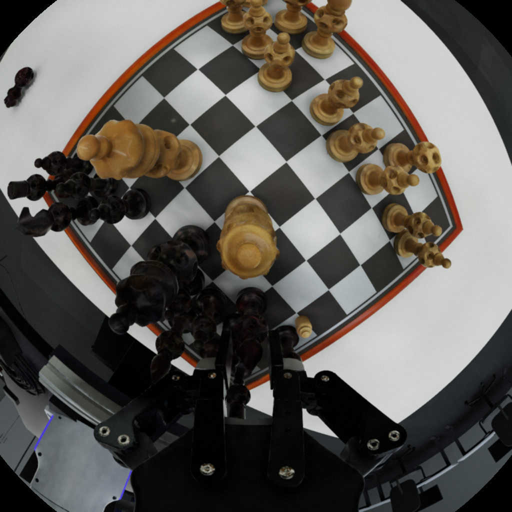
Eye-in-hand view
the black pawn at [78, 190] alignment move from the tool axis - Left 13.3 centimeters, then up 11.4 centimeters.
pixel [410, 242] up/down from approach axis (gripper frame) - Up 6.6 centimeters.
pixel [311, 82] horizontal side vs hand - Right.
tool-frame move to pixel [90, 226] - Left 16.7 centimeters, then up 8.1 centimeters, then forward 5.6 centimeters.
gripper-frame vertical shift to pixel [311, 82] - Up 20.4 centimeters.
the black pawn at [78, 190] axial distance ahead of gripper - 0.6 centimeters.
